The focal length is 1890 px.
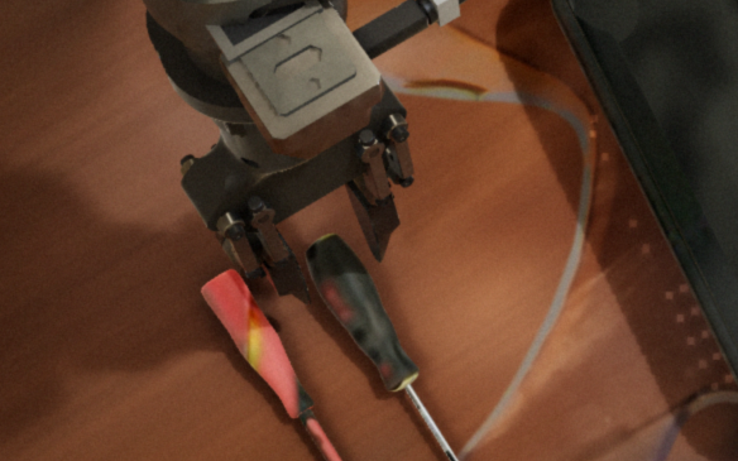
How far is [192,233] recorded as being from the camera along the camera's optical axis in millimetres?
898

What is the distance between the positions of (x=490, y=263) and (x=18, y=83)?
9.61 inches

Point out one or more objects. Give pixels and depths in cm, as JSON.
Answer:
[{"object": "red screwdriver", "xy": [259, 341], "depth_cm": 86.5}]

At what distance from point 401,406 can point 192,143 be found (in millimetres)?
162

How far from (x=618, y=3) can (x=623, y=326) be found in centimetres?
16.0

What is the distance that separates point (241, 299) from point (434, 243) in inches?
3.83

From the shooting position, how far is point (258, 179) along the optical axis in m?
0.74

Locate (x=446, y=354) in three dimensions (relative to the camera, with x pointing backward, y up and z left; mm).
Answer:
(-884, -58, -36)

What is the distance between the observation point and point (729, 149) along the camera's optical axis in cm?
90.5

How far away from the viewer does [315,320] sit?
88.7 cm

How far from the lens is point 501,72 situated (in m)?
0.92

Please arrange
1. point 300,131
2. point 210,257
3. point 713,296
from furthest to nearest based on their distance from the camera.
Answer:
point 210,257 → point 713,296 → point 300,131

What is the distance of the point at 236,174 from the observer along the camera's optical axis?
740mm

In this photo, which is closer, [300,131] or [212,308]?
[300,131]

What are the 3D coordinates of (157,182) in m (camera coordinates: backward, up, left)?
(-0.904, 0.023, 0.101)

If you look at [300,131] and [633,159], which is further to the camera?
[633,159]

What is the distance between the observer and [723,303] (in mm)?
837

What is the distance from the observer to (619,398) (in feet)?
2.88
